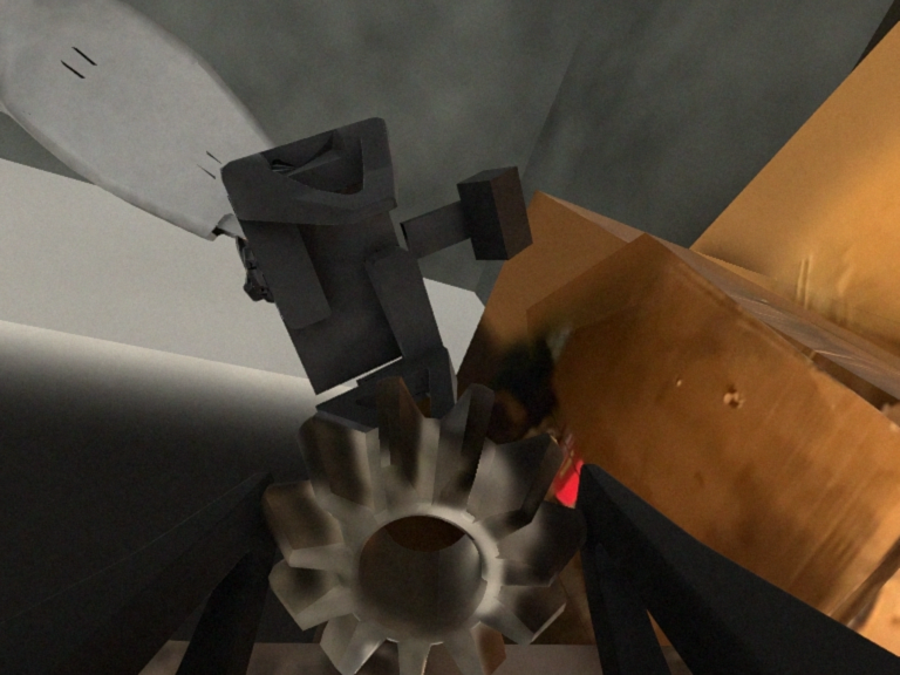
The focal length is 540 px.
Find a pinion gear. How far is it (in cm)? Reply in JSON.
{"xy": [472, 597], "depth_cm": 9.1}
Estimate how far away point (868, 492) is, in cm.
39.5
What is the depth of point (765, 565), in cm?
45.4
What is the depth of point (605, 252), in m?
0.780
